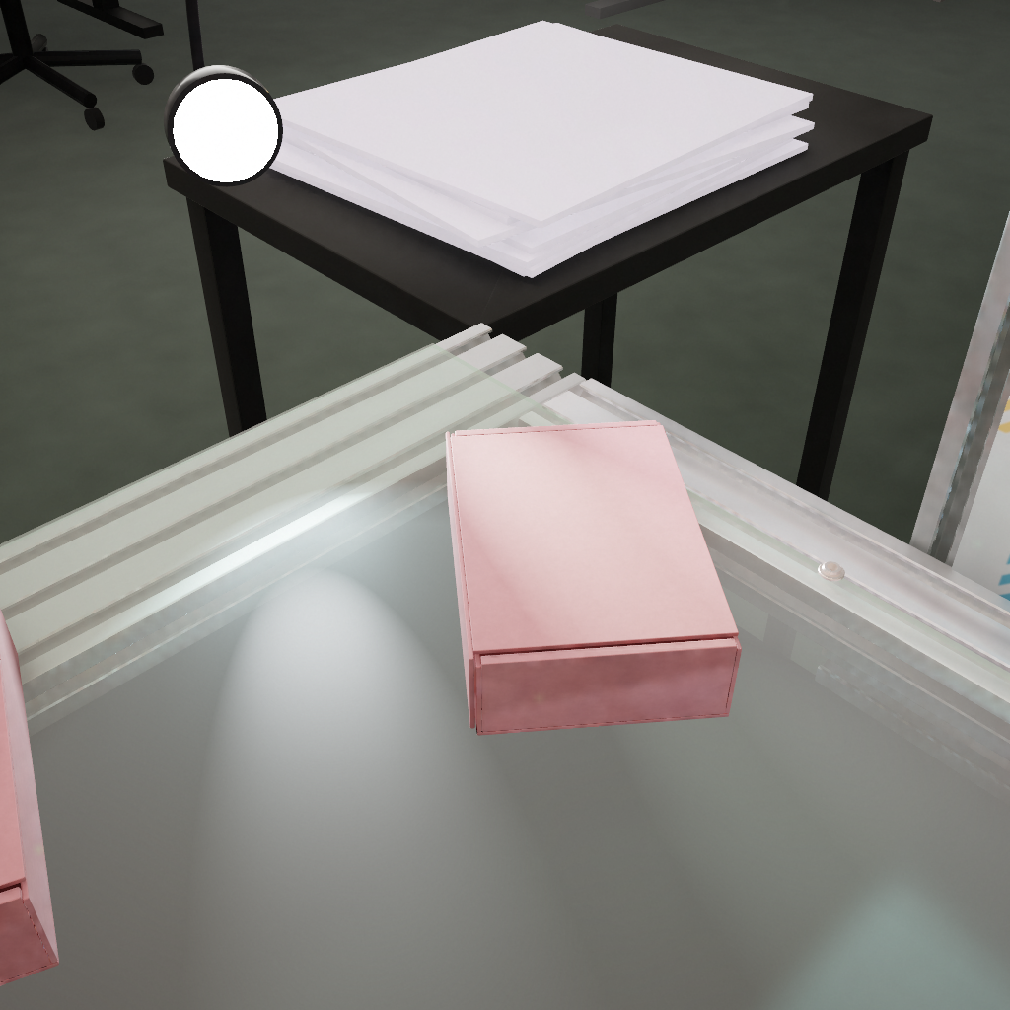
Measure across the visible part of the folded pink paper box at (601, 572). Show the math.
Real size ~ 10.4 cm
Edges: (456, 583), (714, 564)
Apparent size = sqrt((714 - 456)**2 + (583 - 564)**2) = 259 px
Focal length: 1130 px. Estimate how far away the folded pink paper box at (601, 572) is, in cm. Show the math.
Depth = focal length * real size / apparent size = 1130 * 10.4 / 259 = 45.4 cm
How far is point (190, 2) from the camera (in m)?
0.93
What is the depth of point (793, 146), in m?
0.96
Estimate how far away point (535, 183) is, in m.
0.79
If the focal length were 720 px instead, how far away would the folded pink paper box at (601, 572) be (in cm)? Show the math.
Depth = focal length * real size / apparent size = 720 * 10.4 / 259 = 28.9 cm
